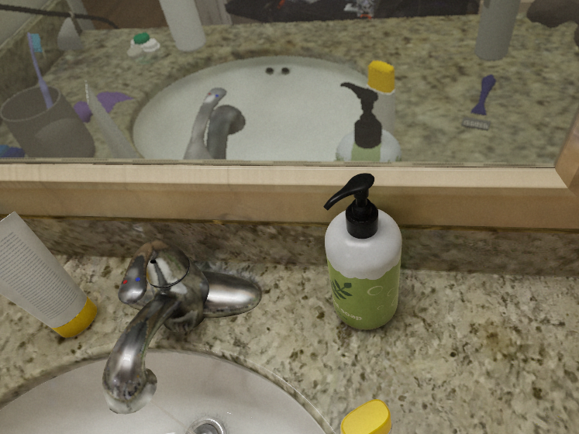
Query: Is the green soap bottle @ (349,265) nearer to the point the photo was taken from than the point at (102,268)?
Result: yes
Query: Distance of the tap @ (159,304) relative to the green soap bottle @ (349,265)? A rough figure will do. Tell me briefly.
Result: Around 19 centimetres, point to point.
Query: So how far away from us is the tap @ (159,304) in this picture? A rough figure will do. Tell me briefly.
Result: I'd estimate 42 centimetres.
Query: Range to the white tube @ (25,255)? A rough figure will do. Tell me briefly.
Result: Looks like 42 centimetres.
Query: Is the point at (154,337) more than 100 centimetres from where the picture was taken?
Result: no
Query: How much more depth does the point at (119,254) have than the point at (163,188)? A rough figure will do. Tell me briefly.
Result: Around 11 centimetres, I think.
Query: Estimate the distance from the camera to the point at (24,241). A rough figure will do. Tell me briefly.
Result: Depth: 41 centimetres.
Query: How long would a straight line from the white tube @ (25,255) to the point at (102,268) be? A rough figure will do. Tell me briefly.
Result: 13 centimetres or so.
